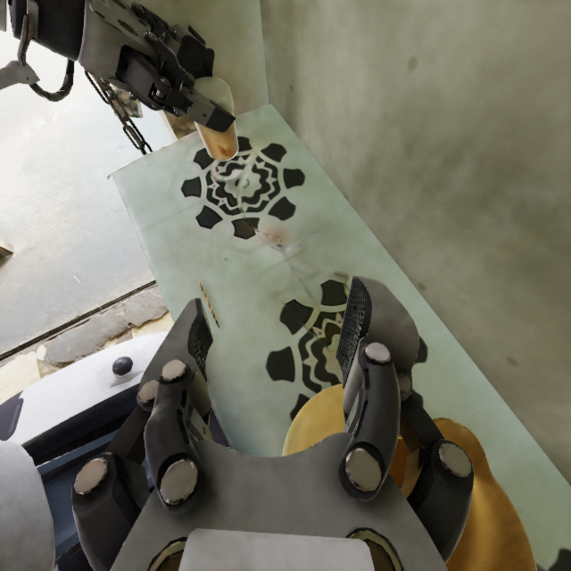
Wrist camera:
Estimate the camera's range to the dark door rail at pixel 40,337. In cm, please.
100.7 cm
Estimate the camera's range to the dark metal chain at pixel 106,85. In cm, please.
32.6 cm
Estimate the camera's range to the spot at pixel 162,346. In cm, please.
9.6 cm
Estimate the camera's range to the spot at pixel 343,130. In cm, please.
25.8 cm
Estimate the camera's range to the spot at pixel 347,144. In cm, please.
26.3 cm
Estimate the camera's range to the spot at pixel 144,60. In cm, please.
18.1 cm
